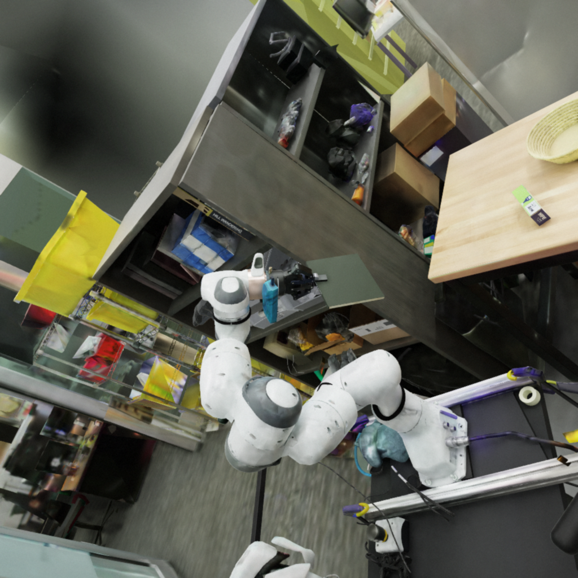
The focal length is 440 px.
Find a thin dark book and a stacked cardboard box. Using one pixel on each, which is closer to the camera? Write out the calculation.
Thin dark book: at (350, 273), depth ≈ 129.5 cm
Stacked cardboard box: at (425, 83), depth ≈ 198.0 cm
Depths: 129.5 < 198.0
Answer: thin dark book
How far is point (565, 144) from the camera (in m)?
1.287
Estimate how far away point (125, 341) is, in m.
2.379
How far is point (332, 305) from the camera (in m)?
1.194
